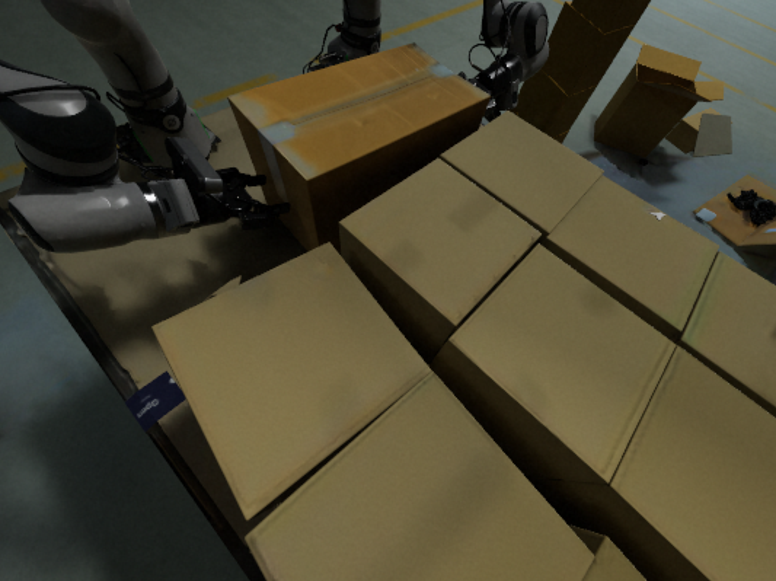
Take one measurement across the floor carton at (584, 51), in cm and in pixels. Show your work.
True size: about 39.7 cm
Edge pixels: (549, 36), (611, 63)
Size in pixels = sqrt((611 - 549)^2 + (63 - 36)^2) = 68 px
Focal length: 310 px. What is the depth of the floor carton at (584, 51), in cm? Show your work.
Depth = focal length * true size / size in pixels = 310 * 39.7 / 68 = 181.0 cm
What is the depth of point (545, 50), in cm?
88.5
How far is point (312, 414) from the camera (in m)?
0.374
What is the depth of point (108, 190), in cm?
44.4
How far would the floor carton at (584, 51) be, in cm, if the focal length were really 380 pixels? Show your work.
Depth = focal length * true size / size in pixels = 380 * 39.7 / 68 = 221.9 cm
